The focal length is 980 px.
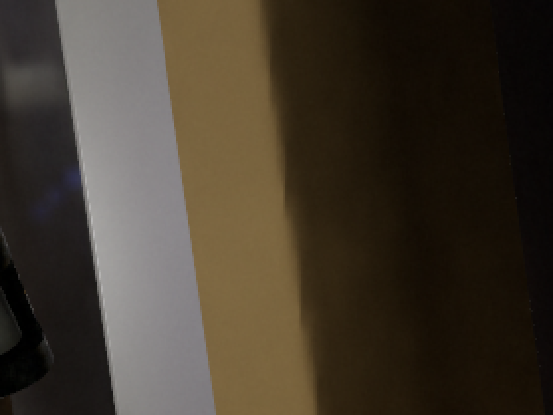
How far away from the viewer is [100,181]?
18.0 centimetres

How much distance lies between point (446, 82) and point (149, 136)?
204mm

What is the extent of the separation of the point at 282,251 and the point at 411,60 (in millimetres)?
88

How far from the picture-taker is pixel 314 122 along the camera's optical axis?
344 millimetres

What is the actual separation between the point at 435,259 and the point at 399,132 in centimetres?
4.8

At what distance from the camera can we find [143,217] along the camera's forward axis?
183 mm

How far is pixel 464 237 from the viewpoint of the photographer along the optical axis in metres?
0.36

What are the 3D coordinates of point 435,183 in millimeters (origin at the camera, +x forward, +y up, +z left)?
(359, 9, -58)

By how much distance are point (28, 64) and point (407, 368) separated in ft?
0.61

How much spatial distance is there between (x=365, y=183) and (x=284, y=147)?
0.108 feet

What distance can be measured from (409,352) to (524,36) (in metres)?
0.17

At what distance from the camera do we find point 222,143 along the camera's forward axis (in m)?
0.33

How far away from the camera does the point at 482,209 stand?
14.40 inches

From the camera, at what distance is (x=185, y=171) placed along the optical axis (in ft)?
1.06

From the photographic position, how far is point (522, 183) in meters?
0.21

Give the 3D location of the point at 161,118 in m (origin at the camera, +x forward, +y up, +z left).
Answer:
(0.186, 0.016, 0.021)

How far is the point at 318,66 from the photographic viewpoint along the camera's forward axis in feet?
1.14

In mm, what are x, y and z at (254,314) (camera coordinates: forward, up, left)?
(327, -36, 7)
